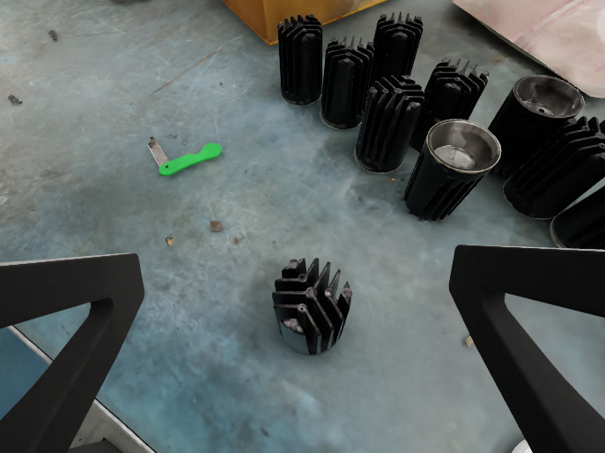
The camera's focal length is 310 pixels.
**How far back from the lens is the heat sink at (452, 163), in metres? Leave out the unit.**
0.233

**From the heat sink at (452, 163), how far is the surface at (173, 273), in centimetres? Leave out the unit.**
23.9

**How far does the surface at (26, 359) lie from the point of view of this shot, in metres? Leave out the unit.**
1.016

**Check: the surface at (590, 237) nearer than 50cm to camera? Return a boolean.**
True

